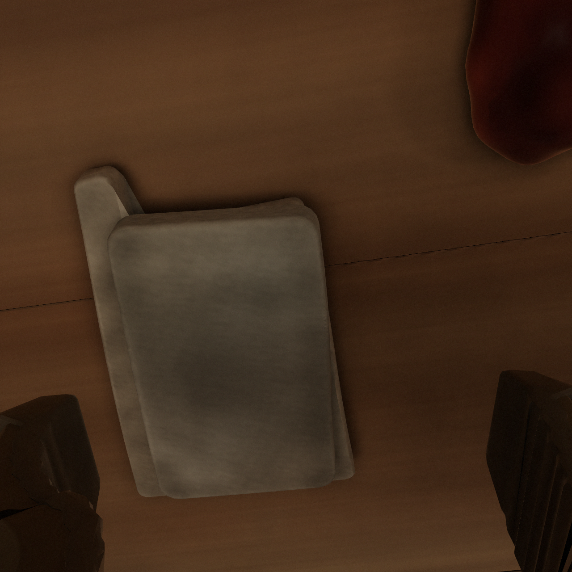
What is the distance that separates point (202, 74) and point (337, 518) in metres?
0.169

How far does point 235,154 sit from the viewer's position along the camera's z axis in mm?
162

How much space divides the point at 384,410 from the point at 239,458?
0.052 m

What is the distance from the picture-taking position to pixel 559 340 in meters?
0.193

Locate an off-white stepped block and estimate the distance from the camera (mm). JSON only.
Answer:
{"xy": [238, 376], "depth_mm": 174}

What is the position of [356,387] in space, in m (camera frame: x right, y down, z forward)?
(0.023, 0.034, 0.201)

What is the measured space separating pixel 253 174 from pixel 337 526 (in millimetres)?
145

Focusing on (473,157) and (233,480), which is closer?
(473,157)

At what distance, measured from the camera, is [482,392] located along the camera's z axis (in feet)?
0.666

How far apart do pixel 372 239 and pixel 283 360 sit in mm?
43

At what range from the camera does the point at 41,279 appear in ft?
0.593

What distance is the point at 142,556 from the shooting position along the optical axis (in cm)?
24.4

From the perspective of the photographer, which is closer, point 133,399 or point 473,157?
point 473,157

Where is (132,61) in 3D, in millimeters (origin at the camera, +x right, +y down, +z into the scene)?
(-38, -56, 150)

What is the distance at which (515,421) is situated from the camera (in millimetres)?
128

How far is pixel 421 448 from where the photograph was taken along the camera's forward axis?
0.215 meters

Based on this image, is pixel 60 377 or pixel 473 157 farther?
pixel 60 377

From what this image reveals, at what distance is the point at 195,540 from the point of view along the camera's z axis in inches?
9.42
